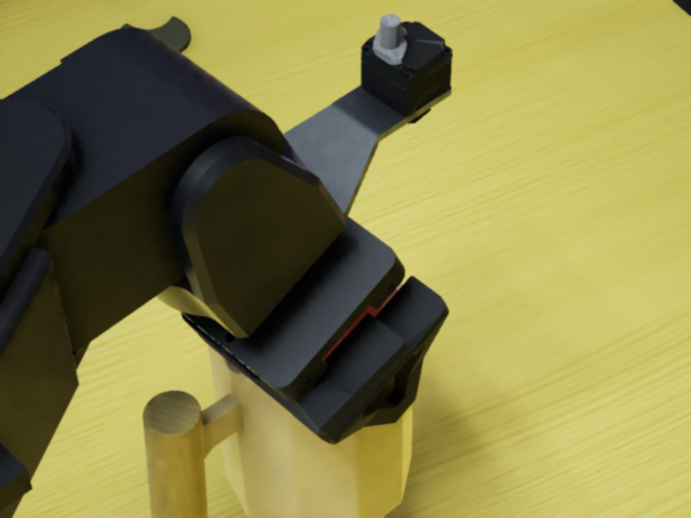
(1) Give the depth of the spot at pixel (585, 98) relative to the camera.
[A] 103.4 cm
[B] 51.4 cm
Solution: A
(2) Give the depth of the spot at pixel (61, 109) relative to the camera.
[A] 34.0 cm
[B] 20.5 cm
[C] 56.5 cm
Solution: C
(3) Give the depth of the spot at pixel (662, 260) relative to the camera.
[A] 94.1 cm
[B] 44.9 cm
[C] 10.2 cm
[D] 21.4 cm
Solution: A
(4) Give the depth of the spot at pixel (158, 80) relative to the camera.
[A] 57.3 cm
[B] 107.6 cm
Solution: A
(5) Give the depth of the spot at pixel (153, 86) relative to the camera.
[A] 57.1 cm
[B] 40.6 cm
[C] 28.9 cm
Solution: A
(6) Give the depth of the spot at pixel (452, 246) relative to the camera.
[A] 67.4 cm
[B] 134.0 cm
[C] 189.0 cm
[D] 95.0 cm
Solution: D
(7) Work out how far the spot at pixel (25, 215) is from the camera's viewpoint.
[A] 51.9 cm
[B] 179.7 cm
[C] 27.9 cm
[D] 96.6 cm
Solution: A
